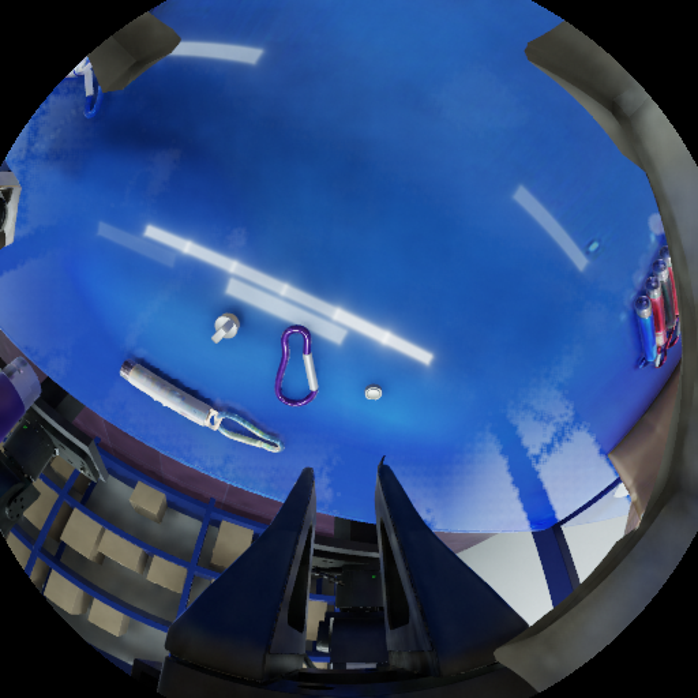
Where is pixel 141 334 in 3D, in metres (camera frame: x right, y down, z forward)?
(-0.115, -0.008, 0.119)

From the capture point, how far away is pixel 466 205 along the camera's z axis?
8.7 centimetres

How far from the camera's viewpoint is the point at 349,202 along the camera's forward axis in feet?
0.292

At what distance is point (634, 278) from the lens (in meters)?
0.093

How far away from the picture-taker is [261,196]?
87mm

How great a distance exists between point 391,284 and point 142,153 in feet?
0.416

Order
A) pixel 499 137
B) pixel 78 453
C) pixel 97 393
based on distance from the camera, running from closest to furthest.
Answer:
pixel 499 137
pixel 97 393
pixel 78 453

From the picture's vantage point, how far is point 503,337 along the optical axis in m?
0.118

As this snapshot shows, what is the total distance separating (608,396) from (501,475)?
11.3 centimetres

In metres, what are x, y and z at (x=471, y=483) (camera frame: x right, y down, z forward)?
(0.101, 0.111, 0.189)

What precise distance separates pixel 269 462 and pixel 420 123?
0.206 m

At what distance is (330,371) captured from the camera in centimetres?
12.9

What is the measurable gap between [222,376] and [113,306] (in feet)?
0.257

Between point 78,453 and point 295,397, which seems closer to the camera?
point 295,397

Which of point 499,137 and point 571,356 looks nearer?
point 499,137

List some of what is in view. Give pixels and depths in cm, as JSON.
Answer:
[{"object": "silver end cap", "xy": [226, 327], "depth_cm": 10.5}, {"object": "purple carabiner clip", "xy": [285, 342], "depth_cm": 11.7}, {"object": "white keychain flashlight", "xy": [199, 413], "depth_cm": 13.4}]

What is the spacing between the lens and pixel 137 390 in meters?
0.142

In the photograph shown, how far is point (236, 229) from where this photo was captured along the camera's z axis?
94mm
